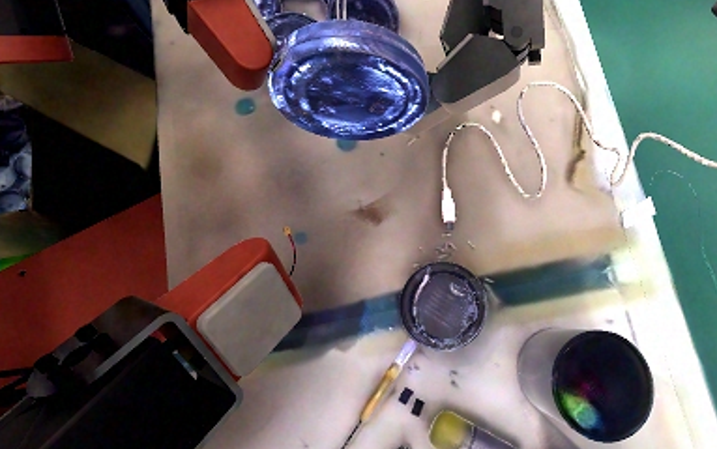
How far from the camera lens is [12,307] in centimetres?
82.2

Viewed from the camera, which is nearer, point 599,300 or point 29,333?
point 599,300

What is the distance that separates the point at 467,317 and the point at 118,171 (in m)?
1.15

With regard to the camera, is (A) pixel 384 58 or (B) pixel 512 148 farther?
(B) pixel 512 148

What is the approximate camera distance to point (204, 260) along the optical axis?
366mm

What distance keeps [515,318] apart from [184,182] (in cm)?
29.2

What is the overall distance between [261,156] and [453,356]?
228mm

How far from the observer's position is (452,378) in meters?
0.33

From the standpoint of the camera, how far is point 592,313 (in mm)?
325

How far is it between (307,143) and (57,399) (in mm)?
301

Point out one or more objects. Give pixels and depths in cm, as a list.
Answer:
- short dark cylinder (453,307): 30.6 cm

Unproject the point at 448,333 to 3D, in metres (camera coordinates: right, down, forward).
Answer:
(0.068, 0.077, 0.303)

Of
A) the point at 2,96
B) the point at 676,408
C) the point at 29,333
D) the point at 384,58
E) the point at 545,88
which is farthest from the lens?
the point at 2,96

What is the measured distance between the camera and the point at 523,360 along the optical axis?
0.31m

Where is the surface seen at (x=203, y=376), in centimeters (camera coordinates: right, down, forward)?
(-4.2, 4.3, 13.5)

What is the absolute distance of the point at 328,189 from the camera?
369 mm

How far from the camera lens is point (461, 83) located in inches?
6.93

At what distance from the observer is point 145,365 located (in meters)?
0.11
